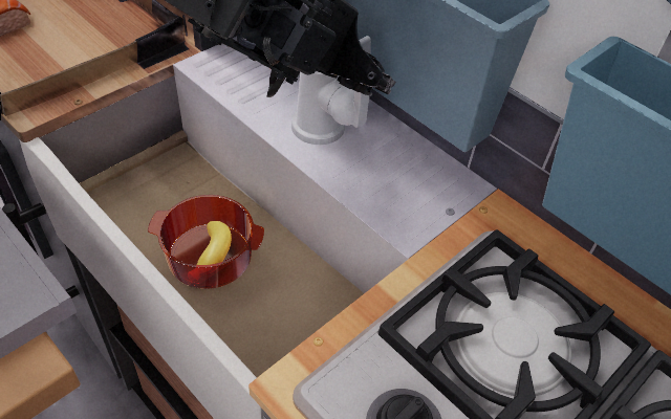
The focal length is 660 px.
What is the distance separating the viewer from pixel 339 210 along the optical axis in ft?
1.833

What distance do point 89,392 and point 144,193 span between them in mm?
451

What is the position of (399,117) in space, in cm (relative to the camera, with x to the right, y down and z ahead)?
(6.1, -8.7, 62.3)

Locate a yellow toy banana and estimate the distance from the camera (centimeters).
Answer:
[222,233], 61.8 centimeters

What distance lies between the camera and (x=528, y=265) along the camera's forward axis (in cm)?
48.3

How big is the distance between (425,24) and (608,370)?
10.74 inches

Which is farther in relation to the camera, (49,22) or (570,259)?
(49,22)

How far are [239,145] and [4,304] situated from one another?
0.261m

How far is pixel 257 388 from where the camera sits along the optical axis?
437 mm

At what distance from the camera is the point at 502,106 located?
20.54 inches

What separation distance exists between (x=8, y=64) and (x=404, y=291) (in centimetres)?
44.9

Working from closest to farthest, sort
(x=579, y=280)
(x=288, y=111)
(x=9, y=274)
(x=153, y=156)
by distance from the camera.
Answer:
(x=9, y=274) < (x=579, y=280) < (x=288, y=111) < (x=153, y=156)

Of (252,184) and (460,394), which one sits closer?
(460,394)

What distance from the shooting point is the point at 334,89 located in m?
0.551

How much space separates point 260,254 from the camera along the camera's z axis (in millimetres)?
630

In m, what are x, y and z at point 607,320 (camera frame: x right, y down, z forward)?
(0.188, 0.076, 0.454)

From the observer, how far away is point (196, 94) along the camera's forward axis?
2.146 feet

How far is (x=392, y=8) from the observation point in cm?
49.0

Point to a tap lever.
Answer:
(353,103)
